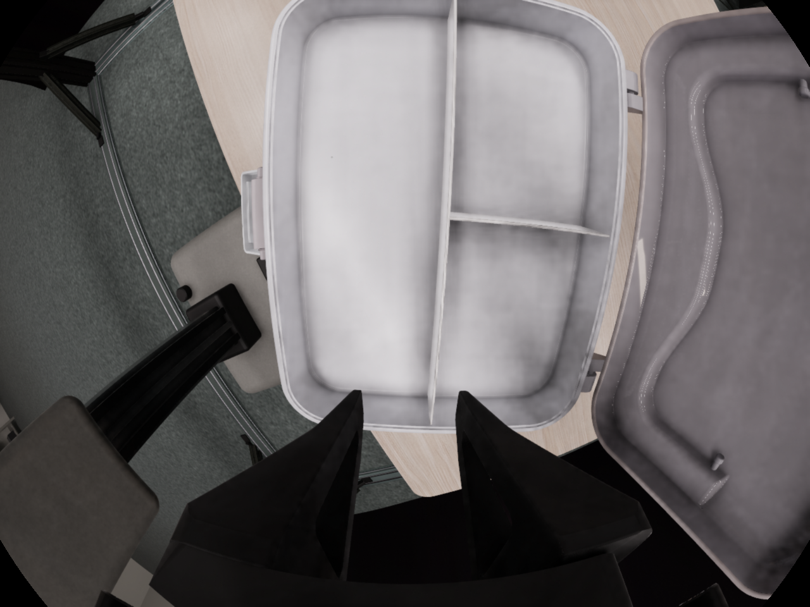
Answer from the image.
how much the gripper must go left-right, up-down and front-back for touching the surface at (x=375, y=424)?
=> Left 0.017 m / down 0.045 m / forward 0.033 m.
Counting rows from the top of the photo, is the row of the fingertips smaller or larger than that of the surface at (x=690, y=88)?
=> Larger.
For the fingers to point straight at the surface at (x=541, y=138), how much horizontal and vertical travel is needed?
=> Right 0.064 m / up 0.097 m.
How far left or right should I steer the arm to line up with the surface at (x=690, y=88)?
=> Right 0.127 m.
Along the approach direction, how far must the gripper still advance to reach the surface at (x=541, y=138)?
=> 0.066 m.
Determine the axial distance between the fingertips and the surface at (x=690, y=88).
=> 0.026 m.
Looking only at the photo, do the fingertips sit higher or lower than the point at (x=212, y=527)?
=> Higher.
